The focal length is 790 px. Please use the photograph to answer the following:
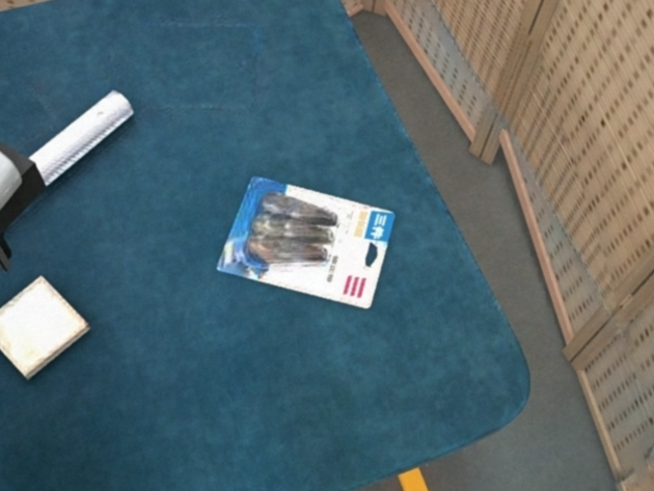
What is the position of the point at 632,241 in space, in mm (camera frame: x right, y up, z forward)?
(498, 7, 1293)

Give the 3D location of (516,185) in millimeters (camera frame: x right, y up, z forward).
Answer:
(404, 129, 1695)

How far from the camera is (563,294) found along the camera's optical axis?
1584 millimetres

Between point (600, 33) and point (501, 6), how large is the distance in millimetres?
296

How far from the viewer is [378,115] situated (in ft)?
3.174

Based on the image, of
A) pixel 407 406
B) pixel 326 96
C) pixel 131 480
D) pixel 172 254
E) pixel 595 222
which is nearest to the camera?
pixel 131 480

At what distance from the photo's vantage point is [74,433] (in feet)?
2.510

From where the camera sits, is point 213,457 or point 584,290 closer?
point 213,457

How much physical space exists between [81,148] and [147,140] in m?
0.078

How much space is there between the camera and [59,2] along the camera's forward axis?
1.030 meters

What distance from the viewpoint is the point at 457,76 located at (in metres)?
1.793

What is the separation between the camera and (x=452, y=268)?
2.861 feet

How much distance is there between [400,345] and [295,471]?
0.554 feet

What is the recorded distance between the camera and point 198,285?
84.6 centimetres

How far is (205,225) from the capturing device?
88.2 cm

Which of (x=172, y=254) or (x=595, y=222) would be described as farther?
(x=595, y=222)

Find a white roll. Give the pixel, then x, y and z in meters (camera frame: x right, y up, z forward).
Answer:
(102, 125), at (-0.257, 0.137, 0.905)

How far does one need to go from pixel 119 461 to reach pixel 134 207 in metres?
0.283
